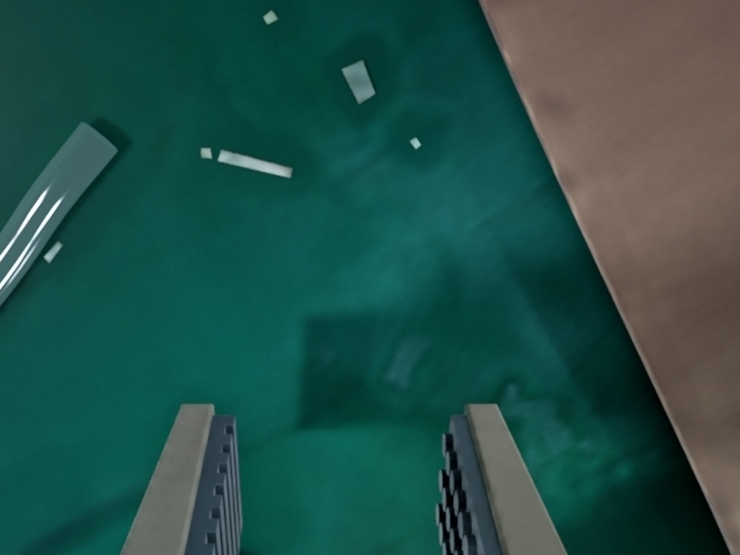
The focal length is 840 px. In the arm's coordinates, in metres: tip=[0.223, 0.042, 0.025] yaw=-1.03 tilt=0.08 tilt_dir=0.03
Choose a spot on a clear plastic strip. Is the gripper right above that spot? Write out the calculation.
Clear plastic strip: at (51, 196)
Where the gripper would land: (330, 390)
Gap right in the image: about -0.040 m
Gap up in the image: about 0.034 m
Image right, in the arm's axes = (cos(yaw), sin(yaw)) = (cos(-1.03), sin(-1.03)) = (0.515, -0.857)
Image up, in the arm's axes = (-sin(yaw), cos(yaw)) = (0.857, 0.515)
Move = gap right * image right + gap up * image up = -0.040 * (0.515, -0.857) + 0.034 * (0.857, 0.515) = (0.009, 0.052) m
New position = tip + move = (0.223, 0.042) + (0.009, 0.052) = (0.232, 0.094) m
Length of the move = sqrt(0.009^2 + 0.052^2) = 0.053 m
Lined up (within 0.02 m)? 0.053 >= 0.02, so no
